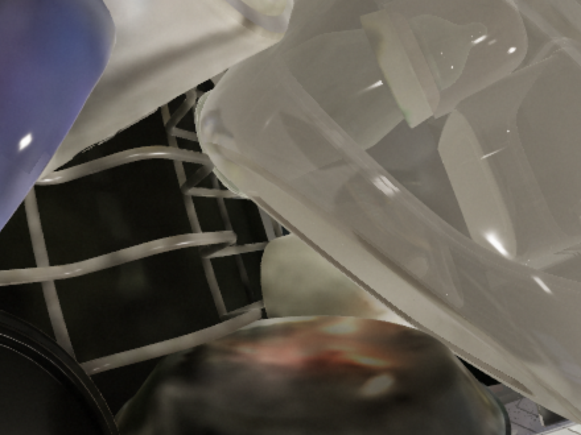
Input: distance from camera to pixel x=303, y=351?
A. 15.4 cm
B. 8.4 cm
C. 4.5 cm
Output: A.
Input: Taking pixel x=44, y=421 as the closer one, how much farther is pixel x=128, y=218?
A. 16.1 cm
B. 8.6 cm
Output: A.
Input: how about pixel x=427, y=431, is it farther than 5.4 cm from the camera
A. No
B. Yes
Output: B.
